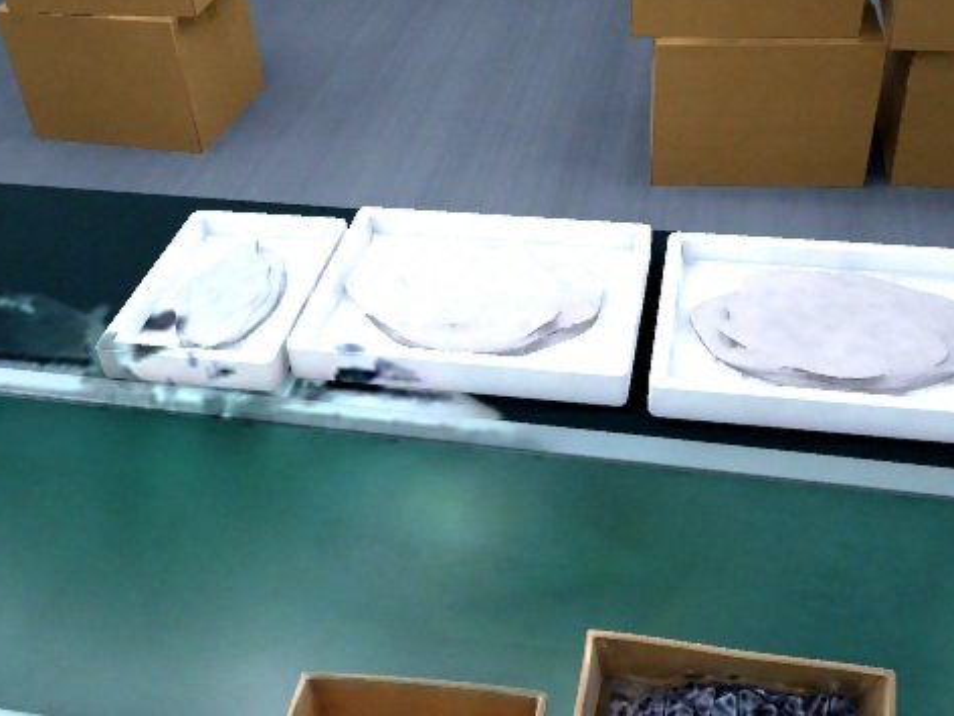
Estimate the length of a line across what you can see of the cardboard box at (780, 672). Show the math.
True size ≈ 21.9 cm
Endpoints: (582, 672), (894, 672)
Size in pixels = 894 - 582 = 312 px
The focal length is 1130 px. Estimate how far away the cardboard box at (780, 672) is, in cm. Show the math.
Distance from the camera = focal length · true size / size in pixels = 1130 · 21.9 / 312 = 79.3 cm
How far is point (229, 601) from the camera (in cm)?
104.9
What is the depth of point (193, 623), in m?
1.030
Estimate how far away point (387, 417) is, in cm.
122.8
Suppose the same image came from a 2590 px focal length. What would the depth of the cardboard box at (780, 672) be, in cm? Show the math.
Distance from the camera = focal length · true size / size in pixels = 2590 · 21.9 / 312 = 181.8 cm
